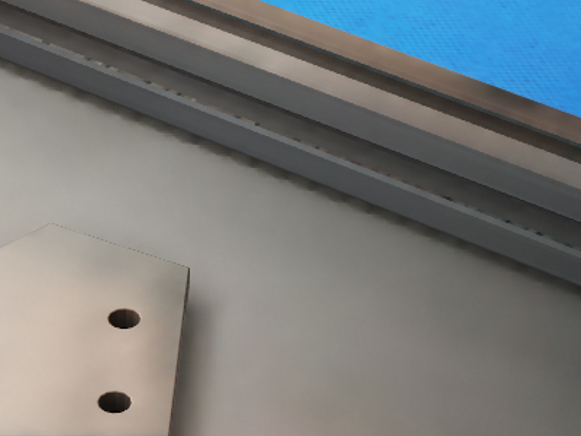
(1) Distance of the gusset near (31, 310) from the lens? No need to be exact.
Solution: I'd say 43 cm.
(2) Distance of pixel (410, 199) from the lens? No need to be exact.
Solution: I'd say 45 cm.
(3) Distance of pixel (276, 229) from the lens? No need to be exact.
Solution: I'd say 46 cm.
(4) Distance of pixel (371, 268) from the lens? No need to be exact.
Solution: I'd say 45 cm.
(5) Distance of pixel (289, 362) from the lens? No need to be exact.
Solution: I'd say 43 cm.
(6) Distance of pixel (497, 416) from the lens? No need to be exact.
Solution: I'd say 42 cm.
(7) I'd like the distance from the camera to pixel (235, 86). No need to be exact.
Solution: Its depth is about 46 cm.
